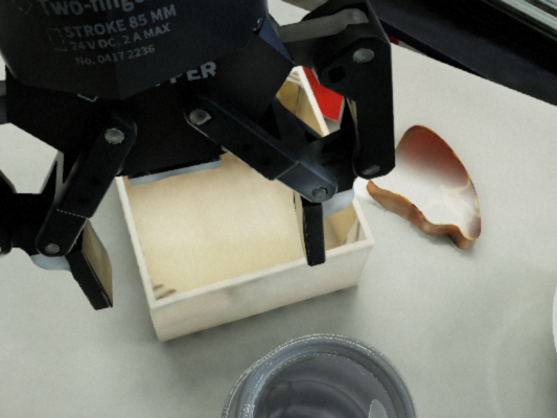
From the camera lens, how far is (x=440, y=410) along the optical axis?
422 millimetres

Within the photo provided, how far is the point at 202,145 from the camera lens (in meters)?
0.220

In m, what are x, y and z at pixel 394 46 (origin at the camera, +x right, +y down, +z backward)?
(0.091, -0.128, -0.550)

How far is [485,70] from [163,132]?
52.2cm

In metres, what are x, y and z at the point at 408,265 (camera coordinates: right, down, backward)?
(0.086, 0.038, -0.464)

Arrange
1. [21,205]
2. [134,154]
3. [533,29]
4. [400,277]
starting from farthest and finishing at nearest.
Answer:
1. [533,29]
2. [400,277]
3. [21,205]
4. [134,154]

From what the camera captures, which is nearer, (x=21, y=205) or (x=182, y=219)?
(x=21, y=205)

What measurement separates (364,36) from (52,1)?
0.086 m

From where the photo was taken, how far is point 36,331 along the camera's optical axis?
42.6cm

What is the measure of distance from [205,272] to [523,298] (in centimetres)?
20.9

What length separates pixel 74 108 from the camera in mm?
201

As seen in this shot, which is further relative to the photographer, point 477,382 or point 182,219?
point 182,219

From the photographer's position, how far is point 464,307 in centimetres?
45.3

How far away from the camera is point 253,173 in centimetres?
48.2

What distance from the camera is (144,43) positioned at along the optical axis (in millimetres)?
162

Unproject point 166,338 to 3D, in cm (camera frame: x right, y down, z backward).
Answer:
(-6.8, 7.8, -42.4)

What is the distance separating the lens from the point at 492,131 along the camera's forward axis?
1.703 ft

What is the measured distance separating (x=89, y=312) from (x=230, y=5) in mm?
307

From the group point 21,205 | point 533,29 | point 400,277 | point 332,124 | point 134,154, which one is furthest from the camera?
point 533,29

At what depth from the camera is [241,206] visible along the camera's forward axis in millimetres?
470

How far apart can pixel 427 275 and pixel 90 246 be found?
26.6 centimetres

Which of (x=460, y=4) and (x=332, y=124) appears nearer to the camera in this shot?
(x=332, y=124)

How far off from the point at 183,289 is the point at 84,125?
0.246 metres
